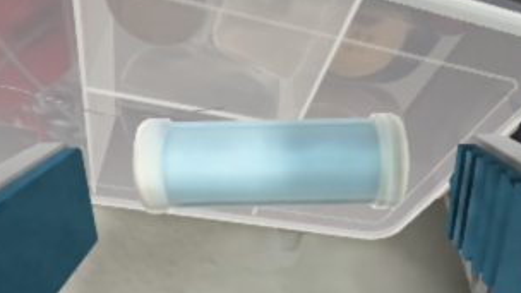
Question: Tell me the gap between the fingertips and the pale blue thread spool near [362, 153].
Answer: Around 2.3 cm to the pale blue thread spool near [362, 153].

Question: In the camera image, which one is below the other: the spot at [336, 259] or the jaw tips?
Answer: In the camera image, the spot at [336, 259] is below the jaw tips.

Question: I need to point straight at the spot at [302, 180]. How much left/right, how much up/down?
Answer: About 0.7 cm to the right and 0.0 cm up.

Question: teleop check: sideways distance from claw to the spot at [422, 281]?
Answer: Just about 5.8 cm to the right.

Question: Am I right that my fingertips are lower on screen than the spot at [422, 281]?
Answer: No.

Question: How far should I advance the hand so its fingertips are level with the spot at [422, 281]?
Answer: 5.4 cm ahead.

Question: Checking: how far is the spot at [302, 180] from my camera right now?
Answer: I'd say 9.2 cm.

